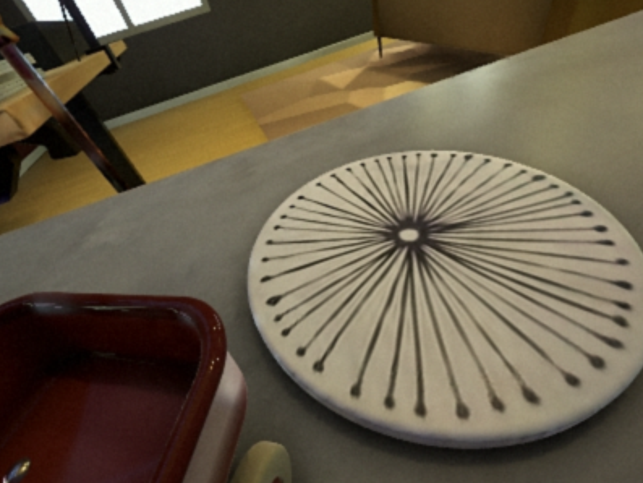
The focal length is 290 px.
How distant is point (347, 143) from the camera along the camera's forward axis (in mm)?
156

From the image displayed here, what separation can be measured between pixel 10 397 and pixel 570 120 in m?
0.198

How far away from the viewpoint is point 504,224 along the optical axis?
0.085m

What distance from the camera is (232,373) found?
0.039 meters

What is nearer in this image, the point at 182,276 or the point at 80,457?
the point at 80,457

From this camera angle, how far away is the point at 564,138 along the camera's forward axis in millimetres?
122

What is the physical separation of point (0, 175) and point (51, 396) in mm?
434

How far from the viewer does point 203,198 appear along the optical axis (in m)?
0.144

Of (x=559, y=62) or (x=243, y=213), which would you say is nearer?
(x=243, y=213)

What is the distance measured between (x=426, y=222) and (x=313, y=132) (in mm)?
112

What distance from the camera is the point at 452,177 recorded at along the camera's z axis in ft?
0.343

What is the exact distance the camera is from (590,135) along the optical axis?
120mm

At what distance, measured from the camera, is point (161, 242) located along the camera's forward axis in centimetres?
12.4

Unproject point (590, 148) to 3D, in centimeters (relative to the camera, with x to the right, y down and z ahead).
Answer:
(10.1, -3.6, 11.4)

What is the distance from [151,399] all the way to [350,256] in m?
0.058

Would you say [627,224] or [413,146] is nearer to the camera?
[627,224]

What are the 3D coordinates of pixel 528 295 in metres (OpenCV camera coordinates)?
(0.047, 0.012, 0.068)
